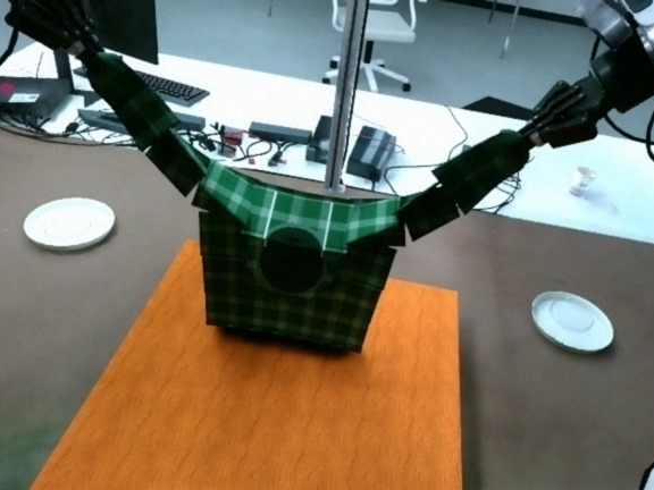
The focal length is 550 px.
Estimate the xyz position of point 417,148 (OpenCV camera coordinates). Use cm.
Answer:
(30.6, -32.8, 185.8)

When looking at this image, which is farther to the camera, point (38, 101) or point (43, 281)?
point (38, 101)

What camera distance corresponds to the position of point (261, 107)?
1.960 meters

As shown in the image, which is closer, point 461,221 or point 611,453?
point 611,453

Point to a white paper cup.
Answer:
(578,182)

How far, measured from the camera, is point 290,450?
83.5 cm

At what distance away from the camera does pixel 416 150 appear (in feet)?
6.052

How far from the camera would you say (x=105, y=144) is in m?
1.621

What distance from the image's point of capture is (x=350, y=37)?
51.54 inches

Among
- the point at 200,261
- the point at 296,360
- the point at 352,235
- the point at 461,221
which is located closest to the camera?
the point at 352,235

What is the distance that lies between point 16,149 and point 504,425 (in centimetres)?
142.4

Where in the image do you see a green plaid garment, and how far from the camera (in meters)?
[283, 282], 0.837 meters

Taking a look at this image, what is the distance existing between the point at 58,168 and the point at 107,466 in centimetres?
97.1

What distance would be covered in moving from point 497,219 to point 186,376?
1.003m

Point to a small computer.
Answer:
(18, 90)

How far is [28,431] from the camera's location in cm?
91.8

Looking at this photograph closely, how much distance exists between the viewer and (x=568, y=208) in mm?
1664

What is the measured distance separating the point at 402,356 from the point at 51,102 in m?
1.336

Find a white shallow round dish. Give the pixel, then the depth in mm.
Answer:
[579,341], 1202 mm

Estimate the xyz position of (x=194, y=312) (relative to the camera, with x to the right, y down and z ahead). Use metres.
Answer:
(-0.242, 0.124, 1.036)

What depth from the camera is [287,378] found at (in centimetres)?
93.9
